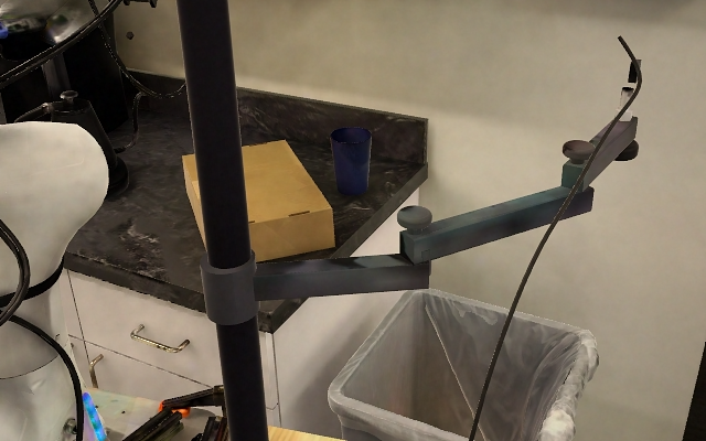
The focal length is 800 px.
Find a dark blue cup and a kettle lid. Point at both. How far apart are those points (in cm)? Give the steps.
Dark blue cup: at (357, 157), depth ≈ 154.5 cm
Kettle lid: at (82, 106), depth ≈ 158.2 cm
Offset across the image ≈ 55.4 cm
Depth offset = 158.2 - 154.5 = 3.7 cm
Distance = √(offset across the image² + depth offset²) = √(55.4² + 3.7²) = 55.5 cm
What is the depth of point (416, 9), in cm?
157.8
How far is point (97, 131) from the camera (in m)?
1.606
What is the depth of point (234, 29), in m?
1.809
